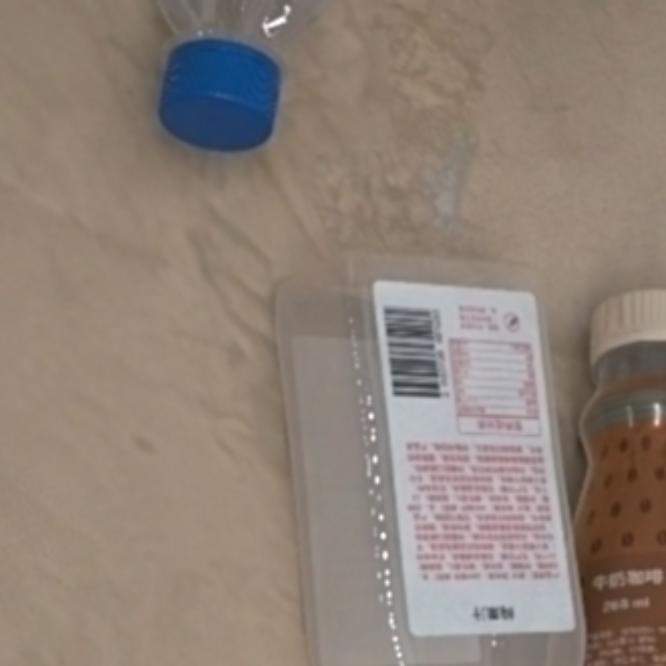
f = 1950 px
Question: distance from camera to the spot at x=266, y=242? Answer in a sentence.
Answer: From where the picture was taken, the spot at x=266, y=242 is about 53.6 centimetres away.

Question: Depth ordering question: the spot at x=467, y=626 in front of the spot at x=393, y=11 relative to the camera? Return a boolean.
Answer: True

Question: Now determine: the spot at x=602, y=155 or the spot at x=208, y=258, which is farther from the camera? Answer in a sentence.
Answer: Depth comparison of the spot at x=602, y=155 and the spot at x=208, y=258: the farther is the spot at x=602, y=155.

Question: What is the true 3D distance from the spot at x=208, y=258 to the spot at x=99, y=252? Answer in a sentence.
Answer: The spot at x=208, y=258 and the spot at x=99, y=252 are 3.3 centimetres apart.

Question: What is the direct line distance between the spot at x=266, y=242 and the spot at x=467, y=626? Answer in a sentence.
Answer: Measured in 3D, the distance from the spot at x=266, y=242 to the spot at x=467, y=626 is 12.1 centimetres.

Question: Tell me the distance from the viewpoint to the spot at x=246, y=560. Answer in a sentence.
Answer: The camera sees the spot at x=246, y=560 at a depth of 50.6 centimetres.

Question: What's the 3D distance the spot at x=602, y=155 to the spot at x=393, y=11? Answer in a sentence.
Answer: The Euclidean distance from the spot at x=602, y=155 to the spot at x=393, y=11 measures 8.3 centimetres.

Question: is the spot at x=99, y=252 closer than 100 centimetres to the camera
Return a boolean.
Answer: True

